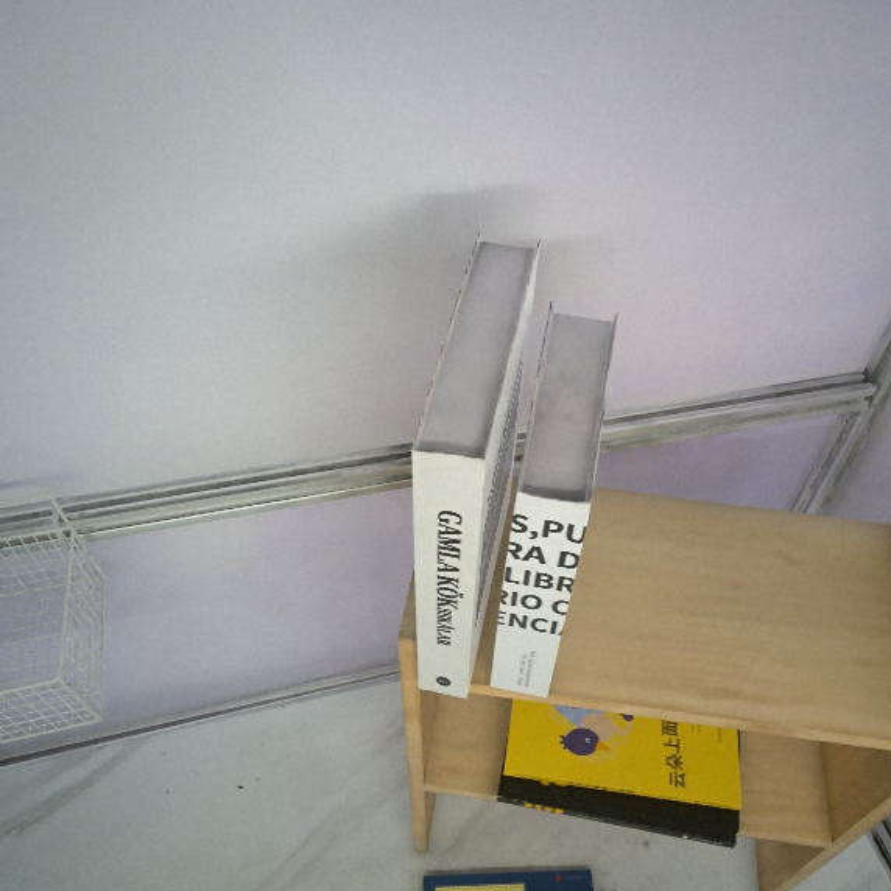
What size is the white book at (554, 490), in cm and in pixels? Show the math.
True size ≈ 25.3 cm
Opposite edges: (522, 693), (582, 318)
Size in pixels = sqrt((582 - 522)^2 + (693 - 318)^2) = 380 px
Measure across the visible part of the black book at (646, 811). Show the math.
True size ≈ 20.9 cm
Opposite edges: (501, 775), (736, 834)
Size in pixels = sqrt((736 - 501)^2 + (834 - 775)^2) = 242 px
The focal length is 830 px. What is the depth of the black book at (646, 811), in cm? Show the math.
Depth = focal length * true size / size in pixels = 830 * 20.9 / 242 = 71.7 cm
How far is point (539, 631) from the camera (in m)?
0.512
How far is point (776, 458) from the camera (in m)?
0.964
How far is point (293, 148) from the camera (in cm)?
52.9
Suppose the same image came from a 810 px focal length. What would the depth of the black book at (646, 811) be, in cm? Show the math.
Depth = focal length * true size / size in pixels = 810 * 20.9 / 242 = 70.0 cm
